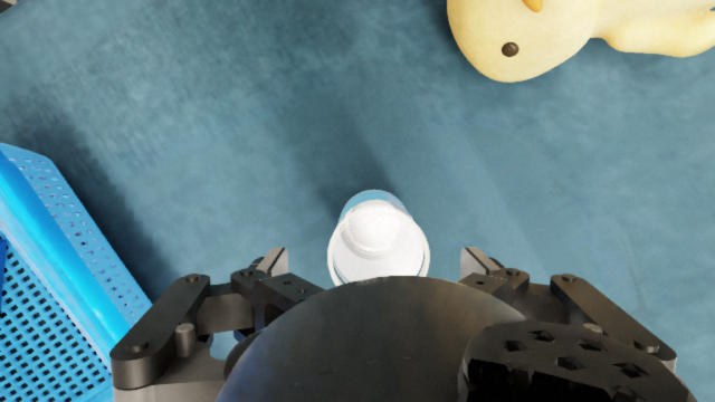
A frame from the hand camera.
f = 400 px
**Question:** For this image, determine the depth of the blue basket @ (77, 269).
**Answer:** 22.7 cm

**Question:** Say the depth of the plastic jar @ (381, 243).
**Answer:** 22.8 cm

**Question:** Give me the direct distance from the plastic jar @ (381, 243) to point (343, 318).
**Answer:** 17.0 cm

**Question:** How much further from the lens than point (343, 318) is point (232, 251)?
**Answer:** 26.3 cm

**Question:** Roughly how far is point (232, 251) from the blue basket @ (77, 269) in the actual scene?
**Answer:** 11.2 cm

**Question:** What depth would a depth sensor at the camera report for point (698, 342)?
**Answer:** 32.6 cm

